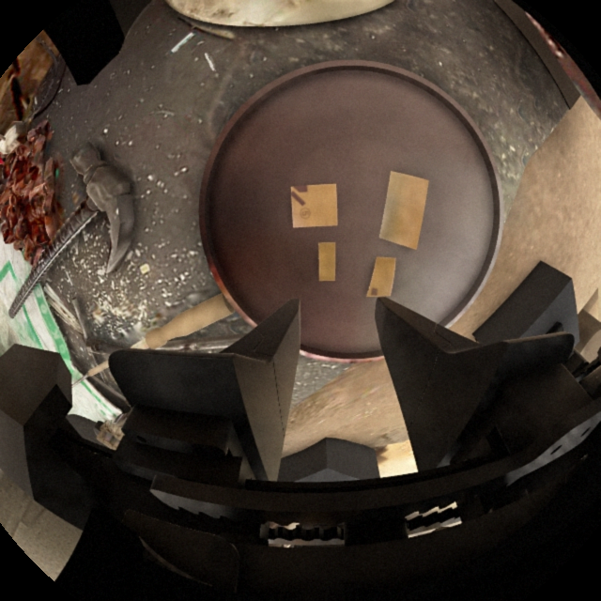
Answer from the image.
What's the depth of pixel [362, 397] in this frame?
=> It's about 29.7 cm away.
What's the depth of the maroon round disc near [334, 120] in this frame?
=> It's about 12.5 cm away.
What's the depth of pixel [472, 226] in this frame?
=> It's about 14.5 cm away.
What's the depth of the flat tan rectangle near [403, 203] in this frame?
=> It's about 14.9 cm away.
